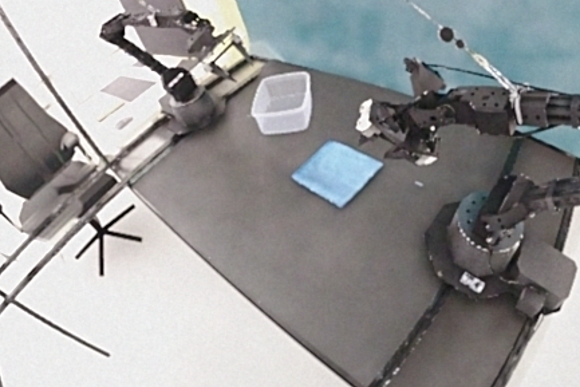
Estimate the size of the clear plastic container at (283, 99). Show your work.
Real size ~ 16.1 cm
Opposite edges: (253, 105), (310, 101)
Apparent size = sqrt((310 - 253)**2 + (105 - 101)**2) = 57 px
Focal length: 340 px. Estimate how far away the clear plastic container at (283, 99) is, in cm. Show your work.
Depth = focal length * real size / apparent size = 340 * 16.1 / 57 = 96.0 cm
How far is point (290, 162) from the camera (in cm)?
82.4
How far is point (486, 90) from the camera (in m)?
0.331
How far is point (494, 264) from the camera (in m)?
0.440
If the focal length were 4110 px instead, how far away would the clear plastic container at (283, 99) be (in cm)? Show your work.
Depth = focal length * real size / apparent size = 4110 * 16.1 / 57 = 1160.9 cm
